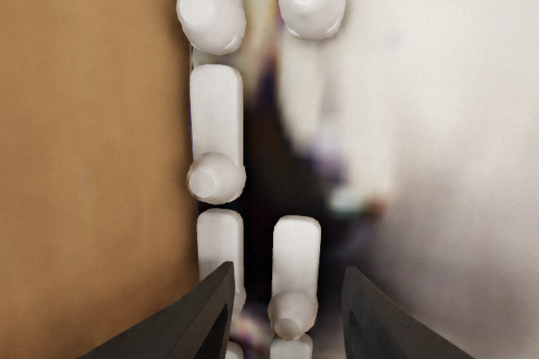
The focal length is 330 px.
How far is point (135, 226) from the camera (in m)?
0.101
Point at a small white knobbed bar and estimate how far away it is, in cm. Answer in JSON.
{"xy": [299, 261], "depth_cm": 12.2}
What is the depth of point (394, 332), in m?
0.070
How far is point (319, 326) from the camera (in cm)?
13.8
